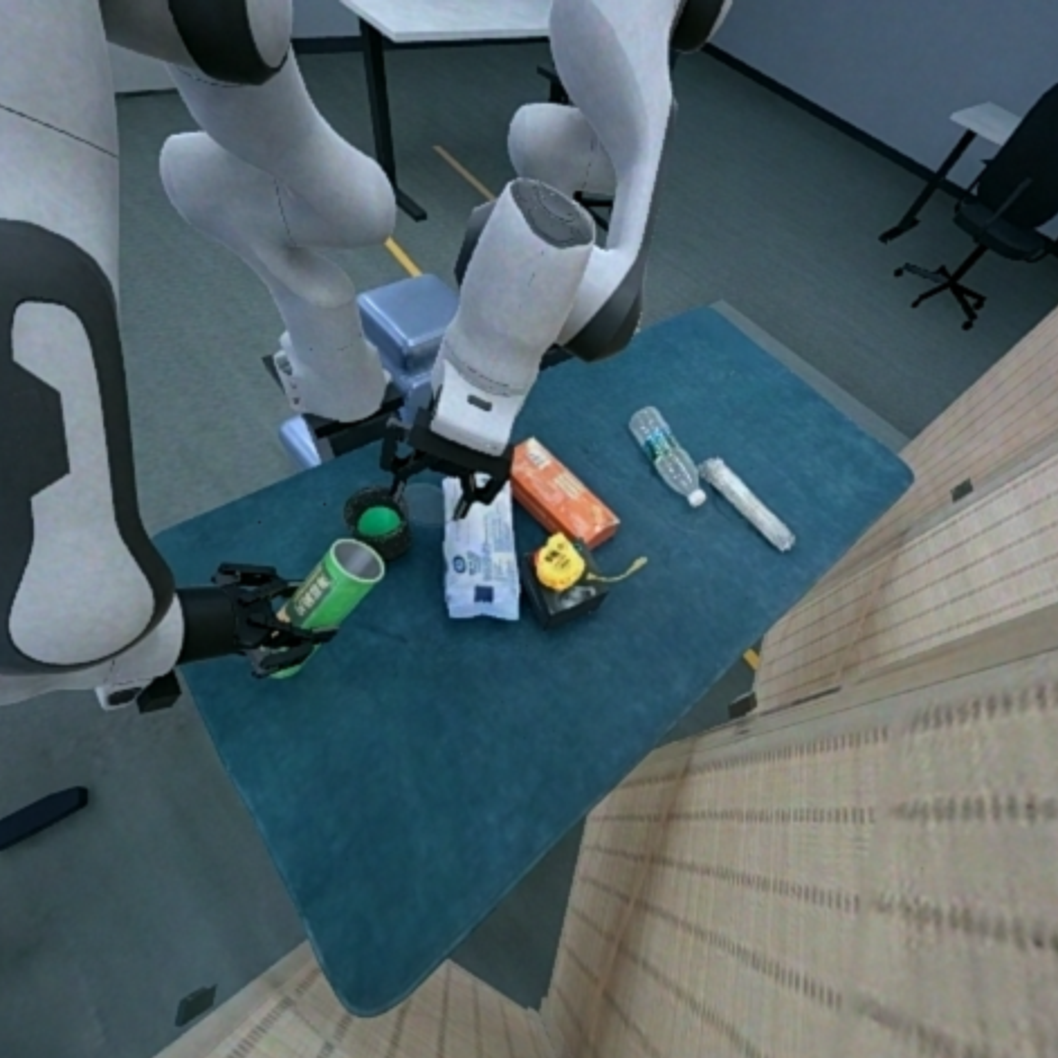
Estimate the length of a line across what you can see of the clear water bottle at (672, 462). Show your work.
Real size ≈ 20.0 cm
Endpoints: (638, 412), (693, 492)
Size in pixels = √((693 - 638)² + (492 - 412)²) = 97 px
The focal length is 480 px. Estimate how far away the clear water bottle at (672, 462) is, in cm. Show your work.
Distance from the camera = focal length · real size / size in pixels = 480 · 20.0 / 97 = 99.0 cm
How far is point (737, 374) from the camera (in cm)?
118.1
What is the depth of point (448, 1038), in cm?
69.8
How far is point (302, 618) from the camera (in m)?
0.554
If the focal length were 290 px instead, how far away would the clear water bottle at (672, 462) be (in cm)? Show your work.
Distance from the camera = focal length · real size / size in pixels = 290 · 20.0 / 97 = 59.8 cm
